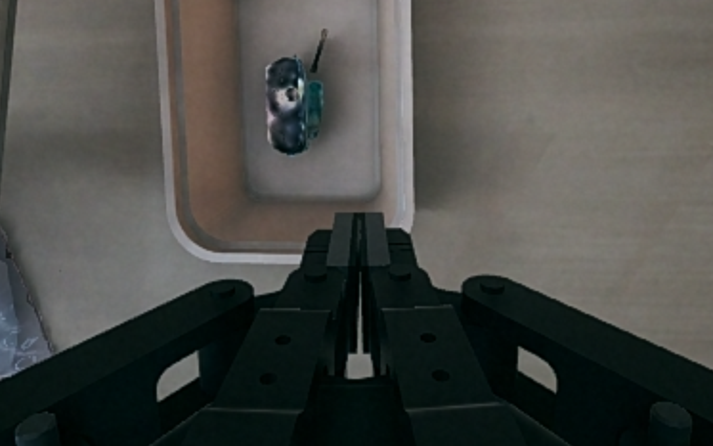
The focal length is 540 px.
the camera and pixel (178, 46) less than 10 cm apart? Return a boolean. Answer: false
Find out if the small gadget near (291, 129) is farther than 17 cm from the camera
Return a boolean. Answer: true
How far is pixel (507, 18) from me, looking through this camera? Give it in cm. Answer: 27.4 cm
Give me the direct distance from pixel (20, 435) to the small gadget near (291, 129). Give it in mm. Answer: 205 mm
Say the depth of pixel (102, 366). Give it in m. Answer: 0.091 m
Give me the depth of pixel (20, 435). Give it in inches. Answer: 3.1 in
